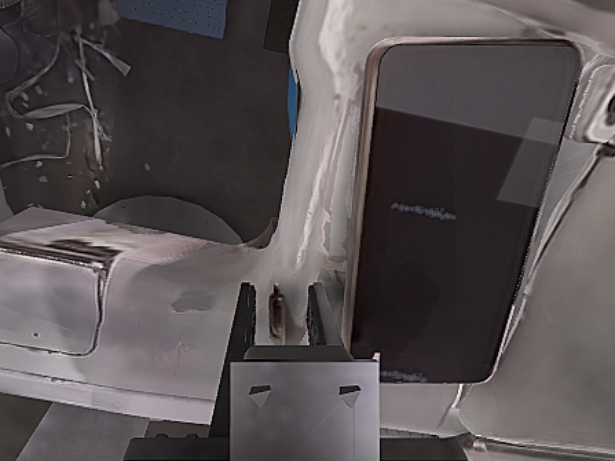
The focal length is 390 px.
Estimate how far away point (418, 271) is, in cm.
17.9
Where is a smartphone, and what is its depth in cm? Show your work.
Position in the image: (421, 211)
Edges: (445, 383), (476, 37)
Size in the image = √((476 − 445)² + (383 − 37)²) = 347 px
Physical size ≈ 16.3 cm
Depth = focal length × physical size / size in the image = 390 × 16.3 / 347 = 18.3 cm
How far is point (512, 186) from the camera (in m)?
0.163
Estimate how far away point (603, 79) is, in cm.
15.5
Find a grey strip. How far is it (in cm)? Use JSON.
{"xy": [40, 114], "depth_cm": 93.1}
